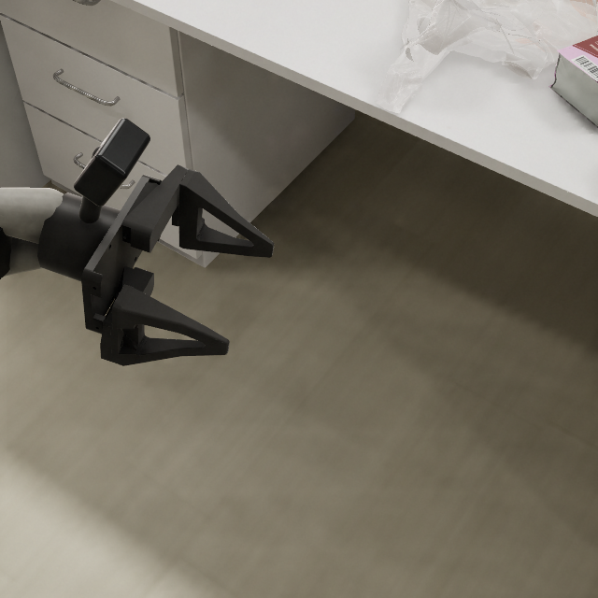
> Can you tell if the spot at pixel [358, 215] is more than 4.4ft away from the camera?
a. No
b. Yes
b. Yes
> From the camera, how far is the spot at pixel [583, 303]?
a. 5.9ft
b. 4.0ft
a. 5.9ft
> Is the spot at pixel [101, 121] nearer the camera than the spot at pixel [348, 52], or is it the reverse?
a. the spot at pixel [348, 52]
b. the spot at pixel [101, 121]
a. the spot at pixel [348, 52]
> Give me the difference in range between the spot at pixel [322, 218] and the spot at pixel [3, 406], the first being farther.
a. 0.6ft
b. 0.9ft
b. 0.9ft
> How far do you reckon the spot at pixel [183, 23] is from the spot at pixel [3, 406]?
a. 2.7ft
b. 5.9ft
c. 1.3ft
a. 2.7ft
